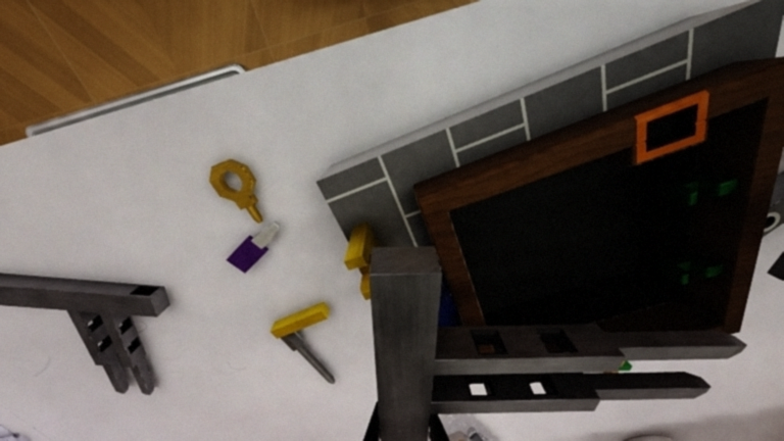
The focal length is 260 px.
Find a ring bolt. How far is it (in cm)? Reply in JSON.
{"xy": [216, 178], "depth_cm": 16.9}
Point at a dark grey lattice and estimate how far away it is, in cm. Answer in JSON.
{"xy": [412, 365], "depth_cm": 8.8}
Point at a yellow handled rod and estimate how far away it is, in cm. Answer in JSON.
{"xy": [285, 326], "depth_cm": 21.6}
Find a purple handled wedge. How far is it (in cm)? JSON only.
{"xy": [250, 253], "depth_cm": 19.4}
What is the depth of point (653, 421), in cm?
30.1
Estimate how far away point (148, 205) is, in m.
0.183
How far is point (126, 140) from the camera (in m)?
0.165
